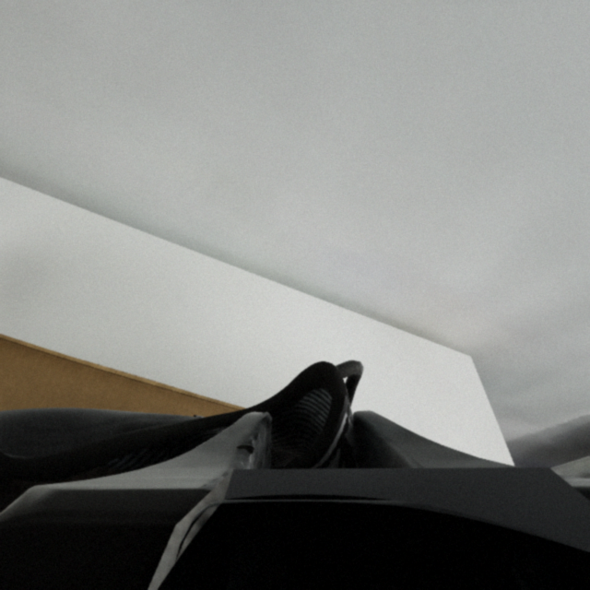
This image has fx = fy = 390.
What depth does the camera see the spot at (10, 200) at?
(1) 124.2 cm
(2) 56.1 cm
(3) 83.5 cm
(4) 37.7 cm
(4) 37.7 cm
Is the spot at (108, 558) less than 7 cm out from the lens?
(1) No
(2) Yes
(2) Yes
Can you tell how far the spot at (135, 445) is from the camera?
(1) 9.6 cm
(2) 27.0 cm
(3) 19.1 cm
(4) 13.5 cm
(1) 9.6 cm
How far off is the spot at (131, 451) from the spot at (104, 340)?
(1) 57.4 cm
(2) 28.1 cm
(2) 28.1 cm
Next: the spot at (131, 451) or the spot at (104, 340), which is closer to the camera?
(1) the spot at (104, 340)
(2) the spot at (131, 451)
(2) the spot at (131, 451)
